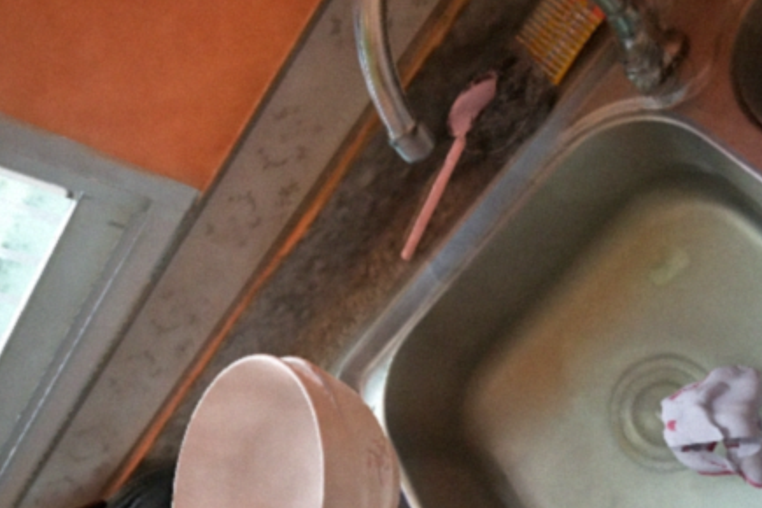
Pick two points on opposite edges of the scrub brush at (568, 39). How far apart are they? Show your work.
Actual span ≈ 3.4 cm
Opposite edges: (554, 28), (585, 52)
Span in pixels = √((585 − 554)² + (52 − 28)²) = 39 px
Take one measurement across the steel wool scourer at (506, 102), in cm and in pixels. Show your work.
Actual span ≈ 8.6 cm
Opposite edges: (495, 155), (516, 57)
Span in pixels = √((516 − 495)² + (155 − 57)²) = 100 px
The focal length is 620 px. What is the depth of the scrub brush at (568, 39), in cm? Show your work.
Depth = focal length × actual span ÷ span in pixels = 620 × 3.4 ÷ 39 = 54.1 cm
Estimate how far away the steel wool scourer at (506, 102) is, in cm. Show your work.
Depth = focal length × actual span ÷ span in pixels = 620 × 8.6 ÷ 100 = 53.3 cm
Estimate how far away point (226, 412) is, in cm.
31.0
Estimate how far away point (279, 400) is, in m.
0.311
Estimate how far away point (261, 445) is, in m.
0.321
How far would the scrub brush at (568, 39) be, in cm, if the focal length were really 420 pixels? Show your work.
Depth = focal length × actual span ÷ span in pixels = 420 × 3.4 ÷ 39 = 36.6 cm
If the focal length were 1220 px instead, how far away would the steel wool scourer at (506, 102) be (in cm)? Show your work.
Depth = focal length × actual span ÷ span in pixels = 1220 × 8.6 ÷ 100 = 104.9 cm
